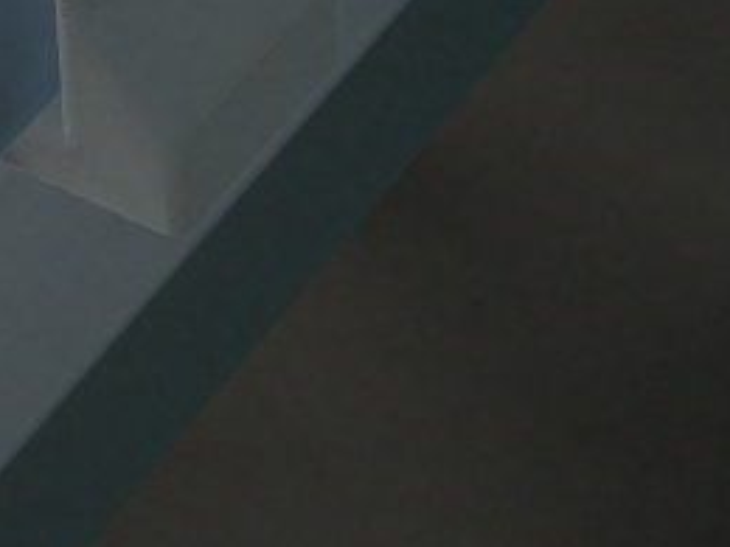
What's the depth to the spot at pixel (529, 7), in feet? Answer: 1.6 ft.
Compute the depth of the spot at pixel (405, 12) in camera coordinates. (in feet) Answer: 1.5 ft.
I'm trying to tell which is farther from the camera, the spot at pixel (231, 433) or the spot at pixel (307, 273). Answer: The spot at pixel (231, 433).
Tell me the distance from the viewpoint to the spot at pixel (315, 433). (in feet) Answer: 4.6 ft.
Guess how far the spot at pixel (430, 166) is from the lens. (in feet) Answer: 4.9 ft.
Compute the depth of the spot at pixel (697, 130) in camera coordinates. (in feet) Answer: 4.9 ft.
